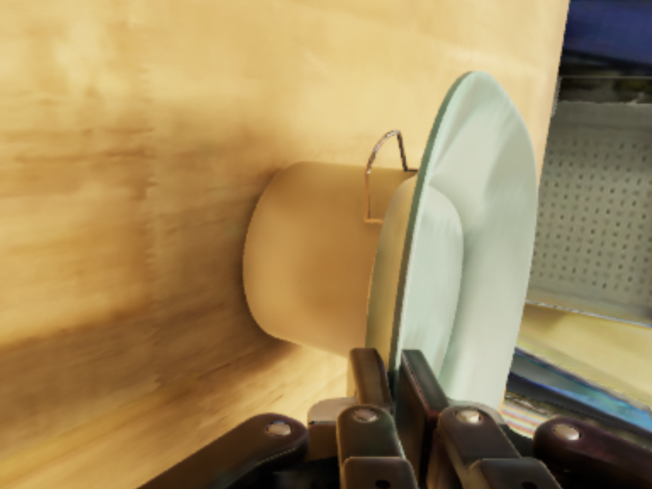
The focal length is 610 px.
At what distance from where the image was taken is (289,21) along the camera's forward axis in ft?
0.916

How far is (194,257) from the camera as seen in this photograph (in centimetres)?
24.8

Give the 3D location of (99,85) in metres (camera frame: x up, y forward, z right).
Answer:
(0.050, 0.201, -0.073)

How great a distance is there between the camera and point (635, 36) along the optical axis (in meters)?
1.493

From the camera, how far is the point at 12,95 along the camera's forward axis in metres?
0.176

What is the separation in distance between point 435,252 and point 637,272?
164.4cm

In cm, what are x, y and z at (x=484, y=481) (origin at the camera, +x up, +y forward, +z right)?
(-4.0, 9.8, 2.6)

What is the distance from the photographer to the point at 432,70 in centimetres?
41.2

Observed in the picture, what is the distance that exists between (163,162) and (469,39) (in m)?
0.301

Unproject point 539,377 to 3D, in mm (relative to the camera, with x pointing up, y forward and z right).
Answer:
(-363, 1621, 568)

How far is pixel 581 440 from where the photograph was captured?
118mm

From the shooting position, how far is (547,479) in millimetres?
97

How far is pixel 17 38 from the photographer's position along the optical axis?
0.577 feet

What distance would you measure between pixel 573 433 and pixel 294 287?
0.155 m

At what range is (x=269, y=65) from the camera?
272 millimetres
